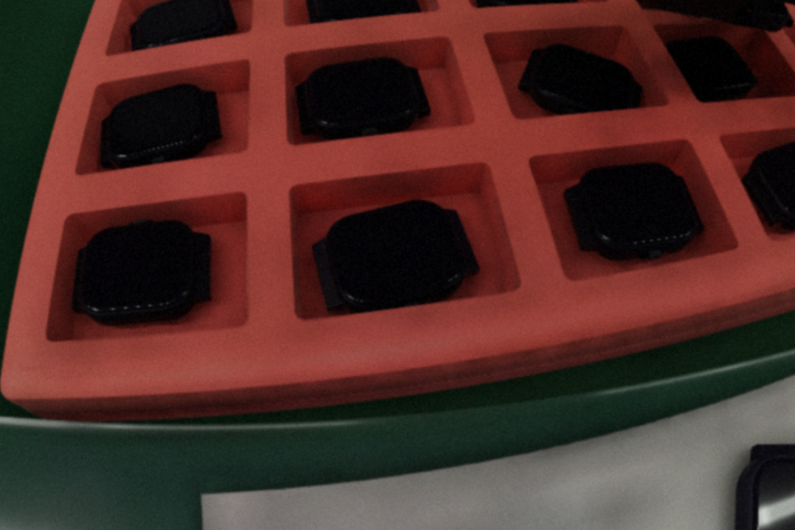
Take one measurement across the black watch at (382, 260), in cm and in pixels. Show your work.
Physical span ≈ 6.1 cm
Edge pixels: (318, 276), (468, 240)
Apparent span = √((468 - 318)² + (276 - 240)²) = 154 px
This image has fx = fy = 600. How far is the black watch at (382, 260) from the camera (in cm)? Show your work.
Depth = focal length × physical span / apparent span = 600 × 6.1 / 154 = 23.8 cm
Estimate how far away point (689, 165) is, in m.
0.25
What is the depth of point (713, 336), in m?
0.23
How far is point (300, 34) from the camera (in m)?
0.29
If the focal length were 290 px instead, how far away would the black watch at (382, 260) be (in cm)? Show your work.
Depth = focal length × physical span / apparent span = 290 × 6.1 / 154 = 11.5 cm
